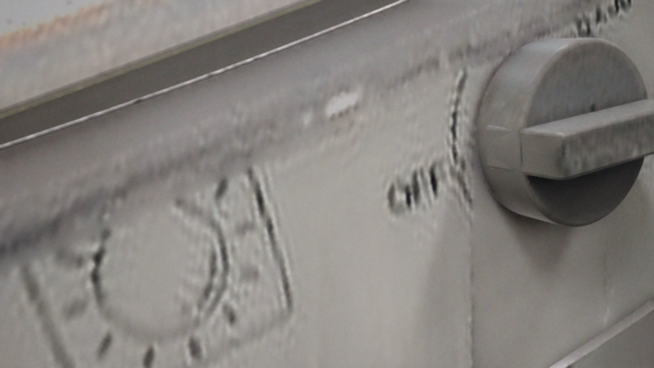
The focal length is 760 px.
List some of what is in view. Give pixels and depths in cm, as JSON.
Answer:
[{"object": "oven knob", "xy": [554, 140], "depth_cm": 14.4}]

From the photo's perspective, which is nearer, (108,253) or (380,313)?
(108,253)

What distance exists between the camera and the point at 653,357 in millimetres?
202

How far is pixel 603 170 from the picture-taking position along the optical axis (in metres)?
0.17

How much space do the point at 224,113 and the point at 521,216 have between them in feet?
0.25

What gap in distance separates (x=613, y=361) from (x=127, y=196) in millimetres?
133

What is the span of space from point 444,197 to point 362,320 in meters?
0.03

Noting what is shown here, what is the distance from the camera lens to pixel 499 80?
16.0cm

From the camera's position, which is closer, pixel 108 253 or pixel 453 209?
pixel 108 253

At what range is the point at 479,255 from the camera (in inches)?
6.66

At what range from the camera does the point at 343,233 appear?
14.9 cm

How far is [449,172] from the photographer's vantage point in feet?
0.53

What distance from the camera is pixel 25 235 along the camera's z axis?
119mm

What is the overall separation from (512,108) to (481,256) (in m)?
0.04

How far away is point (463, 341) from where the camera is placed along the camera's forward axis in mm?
171

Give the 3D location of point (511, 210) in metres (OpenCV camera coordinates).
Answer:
(0.042, 0.006, 0.172)

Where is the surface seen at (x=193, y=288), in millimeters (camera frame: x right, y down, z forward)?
(-24, 19, 135)

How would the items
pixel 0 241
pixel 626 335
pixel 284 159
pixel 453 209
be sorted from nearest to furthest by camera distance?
pixel 0 241 → pixel 284 159 → pixel 453 209 → pixel 626 335
